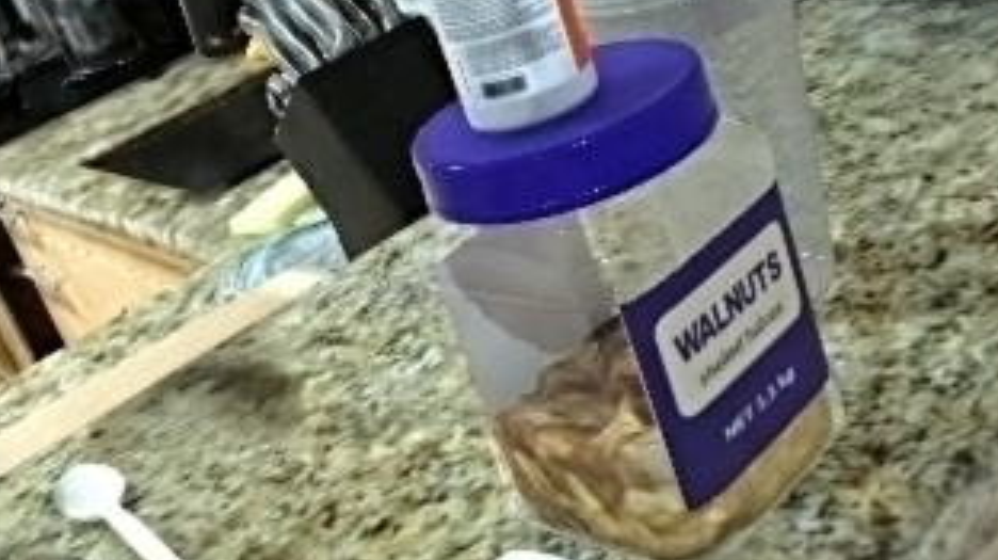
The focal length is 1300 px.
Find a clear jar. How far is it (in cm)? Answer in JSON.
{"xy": [628, 382], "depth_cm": 45.2}
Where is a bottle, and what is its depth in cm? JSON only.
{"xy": [506, 62], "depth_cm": 45.2}
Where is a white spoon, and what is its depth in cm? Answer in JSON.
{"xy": [81, 500], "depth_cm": 70.6}
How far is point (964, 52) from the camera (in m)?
0.855
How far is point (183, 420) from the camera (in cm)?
76.3
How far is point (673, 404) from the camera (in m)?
0.456
